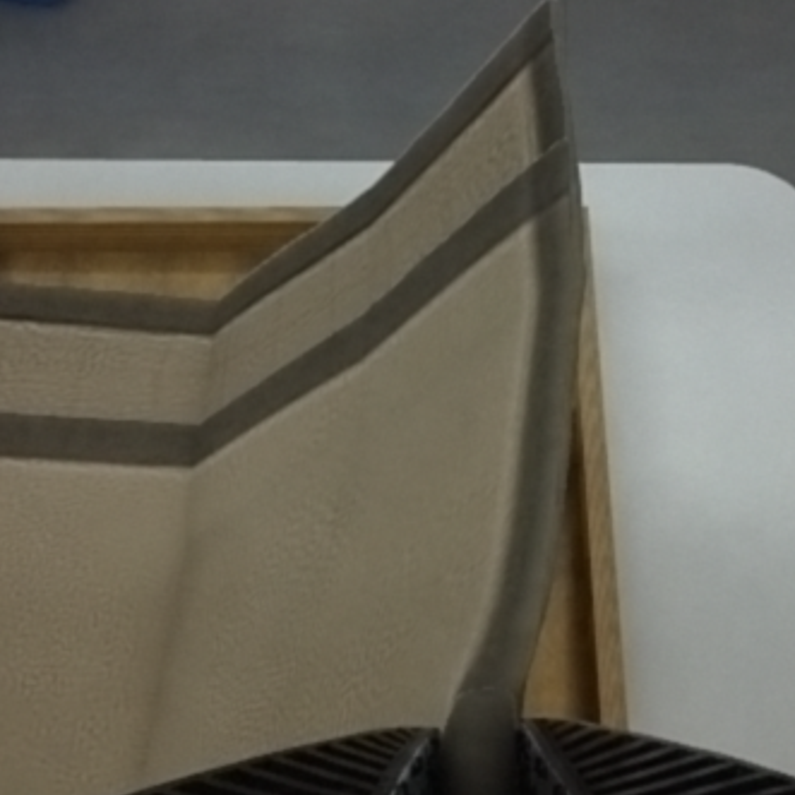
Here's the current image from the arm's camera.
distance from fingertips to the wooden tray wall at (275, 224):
30.2 cm
